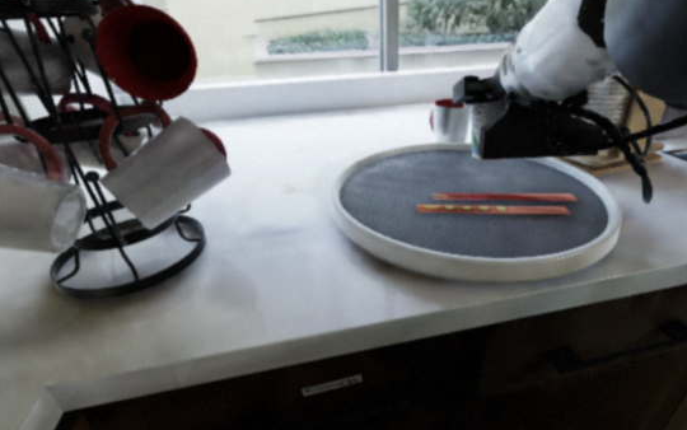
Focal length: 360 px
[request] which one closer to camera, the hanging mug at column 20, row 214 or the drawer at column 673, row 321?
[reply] It's the hanging mug.
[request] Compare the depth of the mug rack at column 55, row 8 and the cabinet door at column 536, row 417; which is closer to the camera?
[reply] The mug rack is closer.
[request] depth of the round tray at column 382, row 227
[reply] Around 0.508 meters.
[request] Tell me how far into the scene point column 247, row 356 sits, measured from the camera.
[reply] It's 0.373 meters away.
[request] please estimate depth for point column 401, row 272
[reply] Roughly 0.455 meters.
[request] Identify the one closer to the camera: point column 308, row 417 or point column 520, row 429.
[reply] Point column 308, row 417 is nearer the lens.
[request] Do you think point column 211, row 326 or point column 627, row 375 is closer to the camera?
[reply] Point column 211, row 326 is closer to the camera.
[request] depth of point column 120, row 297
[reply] Roughly 0.453 meters.
